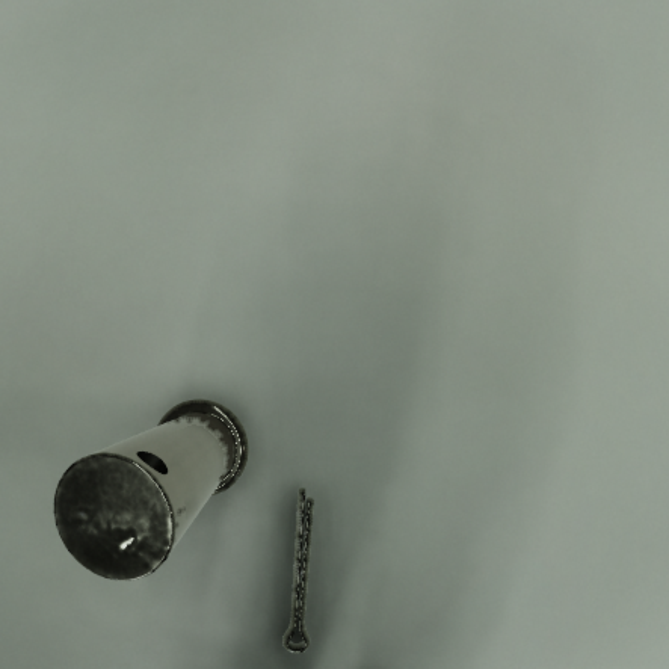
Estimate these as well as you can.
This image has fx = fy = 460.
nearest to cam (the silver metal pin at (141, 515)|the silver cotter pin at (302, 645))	the silver metal pin
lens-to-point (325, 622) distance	119 millimetres
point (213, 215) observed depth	125 millimetres
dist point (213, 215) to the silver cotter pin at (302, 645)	128 millimetres
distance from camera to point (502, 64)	137 millimetres
